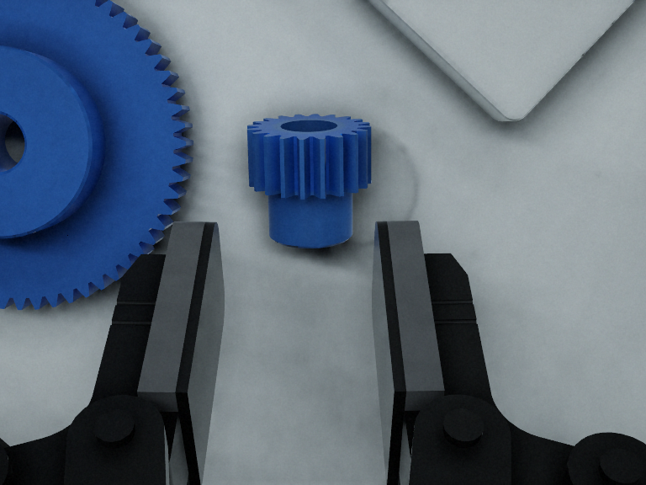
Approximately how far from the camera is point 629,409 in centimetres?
19.0

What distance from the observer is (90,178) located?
0.168 meters

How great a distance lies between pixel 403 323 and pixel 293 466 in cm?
6.9

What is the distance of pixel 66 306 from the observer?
7.43 inches

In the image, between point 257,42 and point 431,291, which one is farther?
point 257,42

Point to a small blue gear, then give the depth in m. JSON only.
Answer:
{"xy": [331, 154], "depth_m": 0.164}

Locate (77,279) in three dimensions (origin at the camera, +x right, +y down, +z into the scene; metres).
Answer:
(-0.046, 0.007, 0.178)

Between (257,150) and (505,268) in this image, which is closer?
(257,150)

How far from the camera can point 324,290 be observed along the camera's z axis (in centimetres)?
18.8

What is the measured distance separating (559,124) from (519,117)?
17 millimetres

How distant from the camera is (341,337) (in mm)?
189

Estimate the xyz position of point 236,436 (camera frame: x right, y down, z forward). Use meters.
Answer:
(-0.017, 0.039, 0.192)

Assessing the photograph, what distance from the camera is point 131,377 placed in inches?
5.20

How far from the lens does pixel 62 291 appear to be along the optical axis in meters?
0.178

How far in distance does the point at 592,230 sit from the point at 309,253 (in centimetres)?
5.5

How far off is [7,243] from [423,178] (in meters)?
0.079

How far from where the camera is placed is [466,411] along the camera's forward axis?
0.393ft

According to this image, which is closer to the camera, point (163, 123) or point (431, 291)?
point (431, 291)
